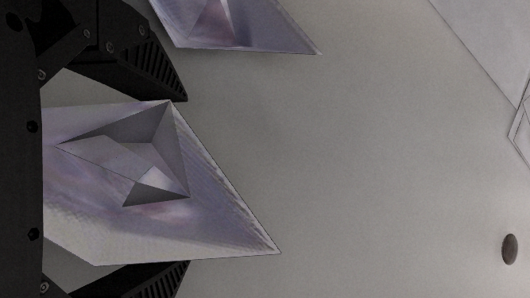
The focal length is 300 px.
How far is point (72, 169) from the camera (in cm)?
18.2
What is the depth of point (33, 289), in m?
0.067
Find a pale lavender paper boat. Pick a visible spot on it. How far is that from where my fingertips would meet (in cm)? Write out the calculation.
Where the fingertips would meet: at (180, 177), depth ≈ 20.2 cm
Pale lavender paper boat: at (159, 203), depth ≈ 20.5 cm
Ahead = object depth - fingertip depth = 20.5 - 20.2 = 0.3 cm
Right of the fingertips ≈ -1.6 cm
Down from the fingertips ≈ 1.8 cm
Distance = √(ahead² + right² + down²) = √(0.3² + (-1.6)² + 1.8²) = 2.4 cm
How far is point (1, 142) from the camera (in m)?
0.061
